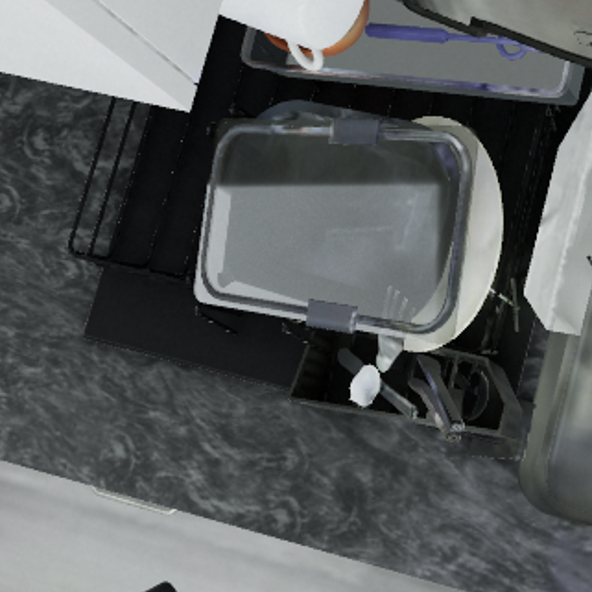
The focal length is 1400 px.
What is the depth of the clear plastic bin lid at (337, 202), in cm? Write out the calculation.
Actual span: about 17.8 cm
Opposite edges: (322, 327), (348, 118)
Apparent span = sqrt((348 - 322)^2 + (327 - 118)^2) = 211 px
Depth = focal length * actual span / apparent span = 1400 * 17.8 / 211 = 118.1 cm
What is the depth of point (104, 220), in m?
1.452
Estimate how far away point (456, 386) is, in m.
1.321
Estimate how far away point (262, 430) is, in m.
1.377
